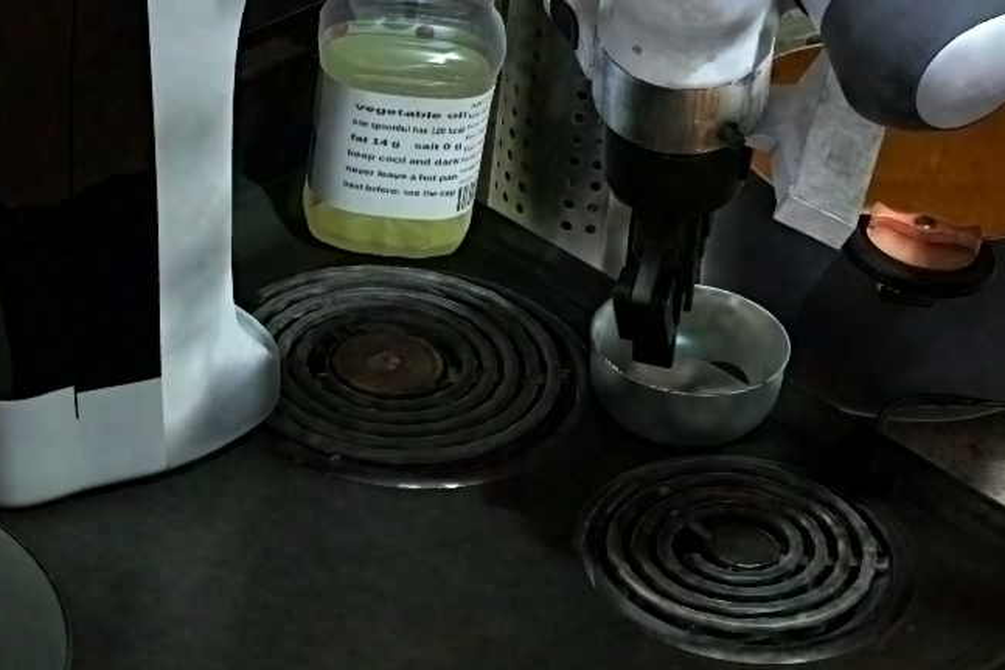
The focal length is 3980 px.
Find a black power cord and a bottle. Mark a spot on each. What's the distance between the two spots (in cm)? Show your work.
Black power cord: at (937, 401), depth ≈ 223.6 cm
Bottle: at (417, 115), depth ≈ 224.0 cm
Gap across the image ≈ 33.4 cm
Depth gap = 224.0 - 223.6 = 0.4 cm
Distance = sqrt(gap across the image^2 + depth gap^2) = sqrt(33.4^2 + 0.4^2) = 33.4 cm
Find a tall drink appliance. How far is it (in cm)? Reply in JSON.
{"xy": [41, 182], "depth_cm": 199.0}
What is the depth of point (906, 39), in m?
1.81
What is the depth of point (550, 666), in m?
2.01
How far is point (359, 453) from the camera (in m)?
2.14
